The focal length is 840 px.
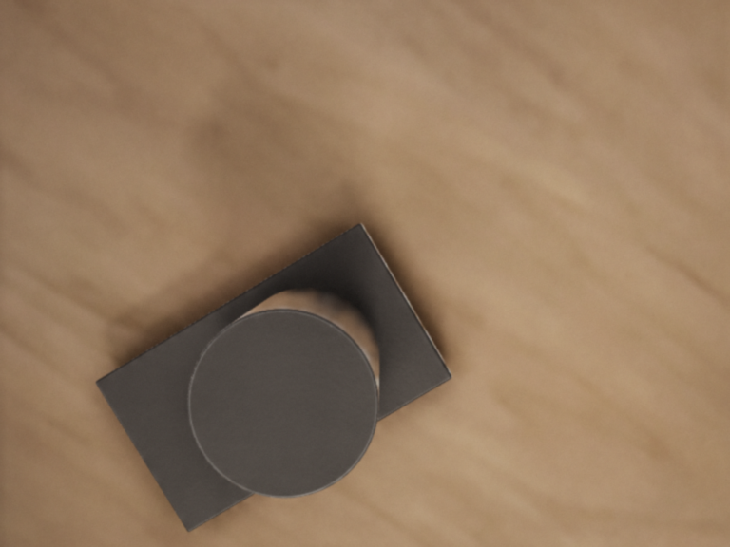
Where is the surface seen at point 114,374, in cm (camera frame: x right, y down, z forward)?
(-6.2, 2.5, 20.8)

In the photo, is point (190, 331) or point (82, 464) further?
point (82, 464)

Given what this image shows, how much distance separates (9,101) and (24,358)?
0.225ft

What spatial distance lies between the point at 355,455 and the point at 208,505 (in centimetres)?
6.9

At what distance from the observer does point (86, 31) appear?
0.722 ft

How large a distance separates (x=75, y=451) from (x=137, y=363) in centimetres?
3.9

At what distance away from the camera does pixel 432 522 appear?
0.23 meters

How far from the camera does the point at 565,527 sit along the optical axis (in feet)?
0.74

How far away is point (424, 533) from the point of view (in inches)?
8.92

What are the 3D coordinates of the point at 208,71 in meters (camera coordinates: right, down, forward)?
(-0.041, -0.053, 0.220)

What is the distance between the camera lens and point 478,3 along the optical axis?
0.22 metres

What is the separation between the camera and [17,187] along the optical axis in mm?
223

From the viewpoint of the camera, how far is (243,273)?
223mm

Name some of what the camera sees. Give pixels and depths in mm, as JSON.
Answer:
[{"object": "dark grey peg", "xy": [242, 370], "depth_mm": 156}]

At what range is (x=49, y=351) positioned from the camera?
226mm

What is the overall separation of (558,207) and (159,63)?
112 millimetres
